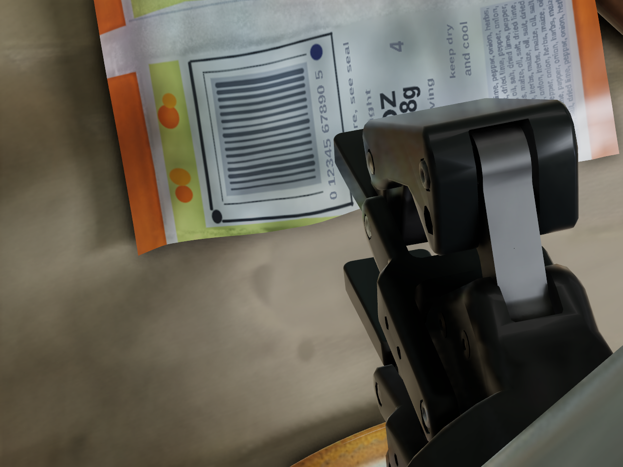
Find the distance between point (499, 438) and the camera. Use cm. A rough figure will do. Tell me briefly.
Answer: Maybe 30cm.
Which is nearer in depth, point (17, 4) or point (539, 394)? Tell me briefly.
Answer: Going with point (539, 394).
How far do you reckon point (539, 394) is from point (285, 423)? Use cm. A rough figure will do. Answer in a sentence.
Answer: That's roughly 19cm.
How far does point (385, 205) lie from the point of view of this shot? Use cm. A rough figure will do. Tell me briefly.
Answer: 38cm or so.
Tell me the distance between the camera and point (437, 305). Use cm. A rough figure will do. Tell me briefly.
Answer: Roughly 35cm from the viewpoint.
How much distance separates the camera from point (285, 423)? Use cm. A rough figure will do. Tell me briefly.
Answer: Estimated at 49cm.
